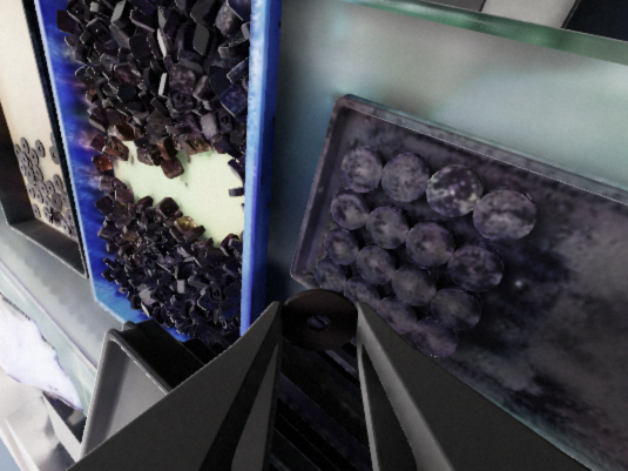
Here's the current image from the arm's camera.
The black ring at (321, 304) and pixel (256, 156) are 14.8 cm apart.
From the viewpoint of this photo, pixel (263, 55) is 19.6 cm away.
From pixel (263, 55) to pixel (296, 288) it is 20.2 cm.
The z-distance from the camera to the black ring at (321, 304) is 10.5 cm.
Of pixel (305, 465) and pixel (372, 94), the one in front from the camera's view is pixel (305, 465).
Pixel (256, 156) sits 22.1 cm from the camera.
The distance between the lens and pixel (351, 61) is 20.9 cm.
